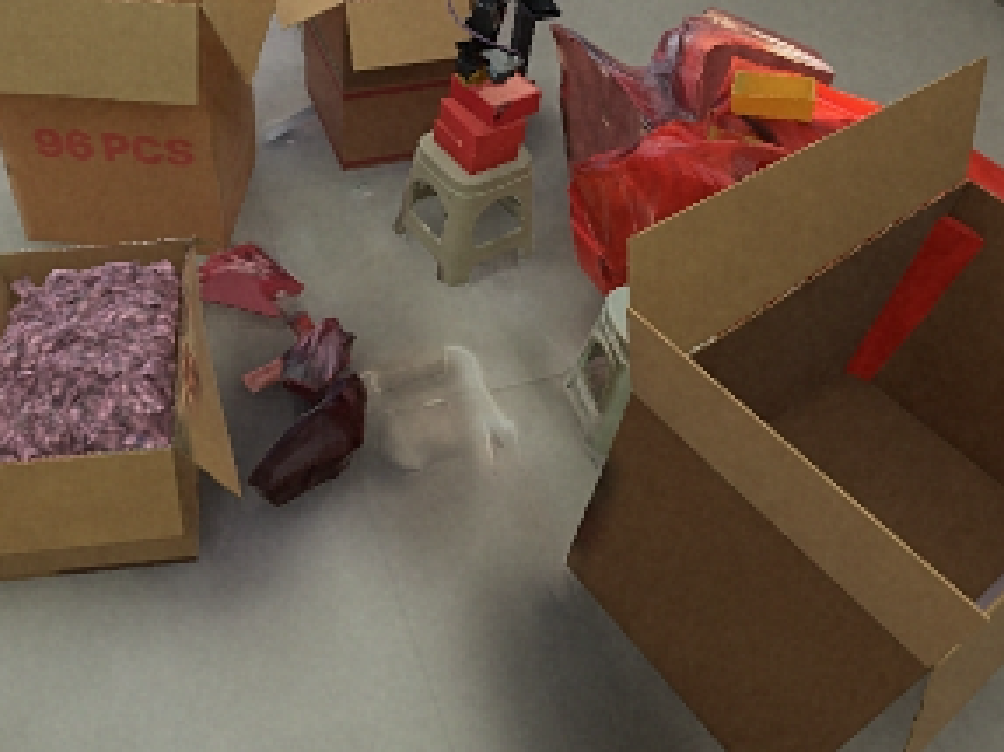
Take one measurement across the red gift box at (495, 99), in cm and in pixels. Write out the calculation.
Real size ≈ 19.1 cm
Edge pixels: (458, 102), (541, 97)
Size in pixels = √((541 - 458)² + (102 - 97)²) = 83 px
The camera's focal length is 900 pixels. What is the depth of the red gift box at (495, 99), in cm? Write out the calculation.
Depth = focal length × real size / size in pixels = 900 × 19.1 / 83 = 207.1 cm
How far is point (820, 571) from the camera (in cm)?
116.6
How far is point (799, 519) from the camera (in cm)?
111.1
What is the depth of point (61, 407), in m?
1.50
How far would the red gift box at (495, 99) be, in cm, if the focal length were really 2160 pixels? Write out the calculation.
Depth = focal length × real size / size in pixels = 2160 × 19.1 / 83 = 497.1 cm
